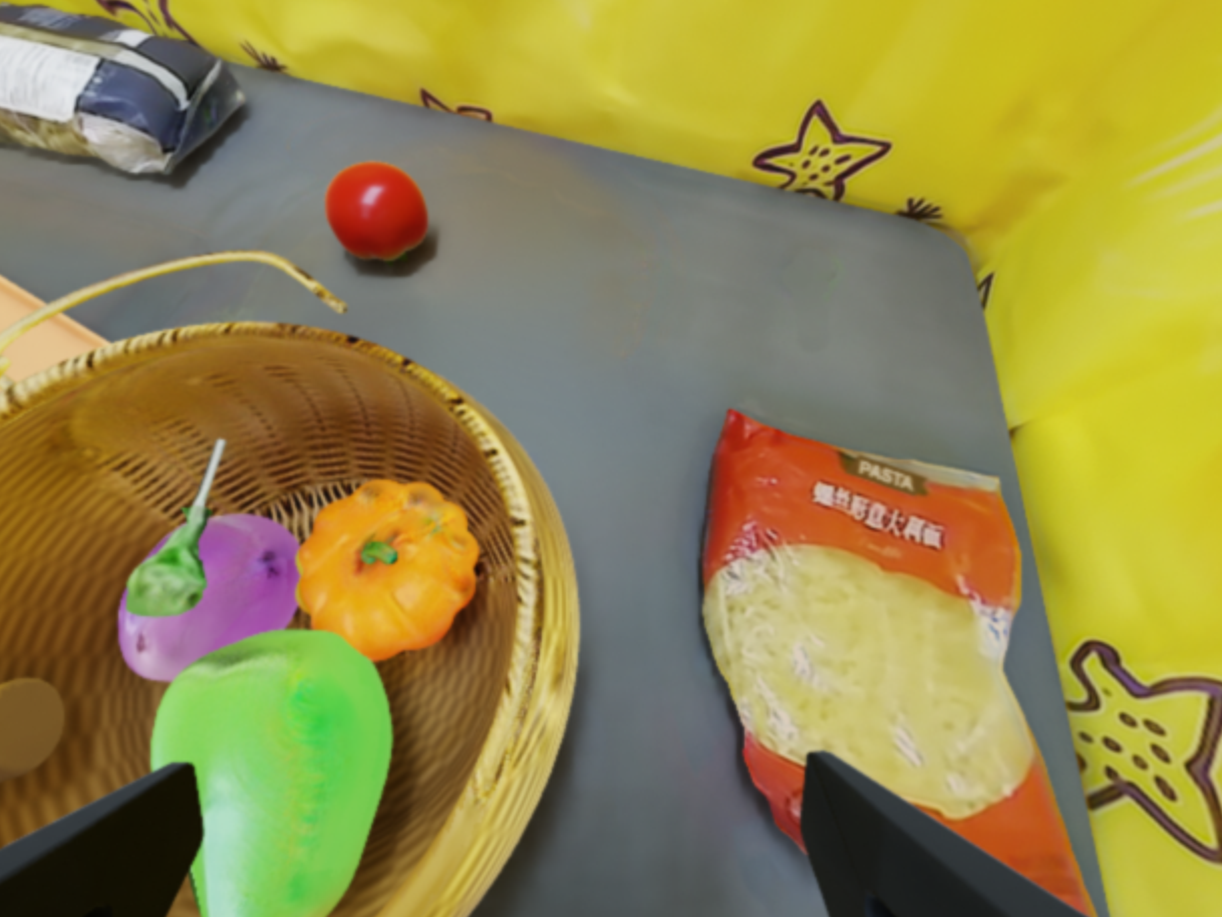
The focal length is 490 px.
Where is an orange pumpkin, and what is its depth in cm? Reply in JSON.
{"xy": [384, 558], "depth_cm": 19.7}
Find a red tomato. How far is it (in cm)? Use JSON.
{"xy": [384, 197], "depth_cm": 33.6}
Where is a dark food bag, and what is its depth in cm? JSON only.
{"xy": [9, 81], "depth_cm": 37.1}
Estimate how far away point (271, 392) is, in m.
0.249
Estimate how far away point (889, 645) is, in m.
0.238
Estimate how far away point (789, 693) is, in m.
0.226
